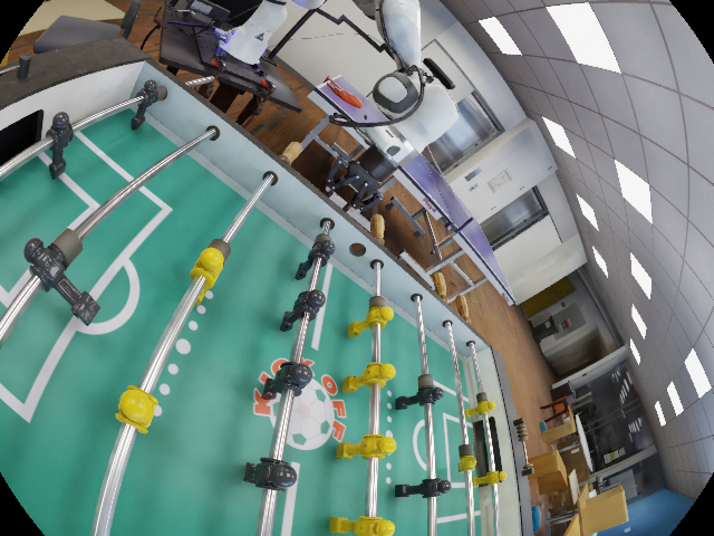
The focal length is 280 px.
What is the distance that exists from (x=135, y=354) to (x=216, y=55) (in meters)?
0.93

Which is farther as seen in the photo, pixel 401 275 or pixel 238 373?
pixel 401 275

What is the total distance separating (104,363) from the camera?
0.21 m

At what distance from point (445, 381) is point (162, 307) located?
0.73 m

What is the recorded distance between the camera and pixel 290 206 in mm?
554

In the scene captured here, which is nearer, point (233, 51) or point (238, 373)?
point (238, 373)

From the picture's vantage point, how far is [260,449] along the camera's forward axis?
30.3 cm

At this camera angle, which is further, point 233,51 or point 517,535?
point 233,51

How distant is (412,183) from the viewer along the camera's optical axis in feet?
6.02

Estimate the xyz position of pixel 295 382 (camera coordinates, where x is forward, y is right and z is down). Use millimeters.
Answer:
(301, -71, 131)

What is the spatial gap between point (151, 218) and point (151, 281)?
0.365ft

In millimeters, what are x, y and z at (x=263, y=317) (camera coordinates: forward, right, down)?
(431, -149, 79)

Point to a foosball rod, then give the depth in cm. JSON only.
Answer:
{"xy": [307, 300], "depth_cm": 39.2}

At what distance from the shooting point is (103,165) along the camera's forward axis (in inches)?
12.15

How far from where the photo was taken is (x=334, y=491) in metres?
0.33

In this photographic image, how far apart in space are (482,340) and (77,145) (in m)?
1.12

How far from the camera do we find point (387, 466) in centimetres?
43.0

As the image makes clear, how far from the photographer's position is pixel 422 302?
718mm
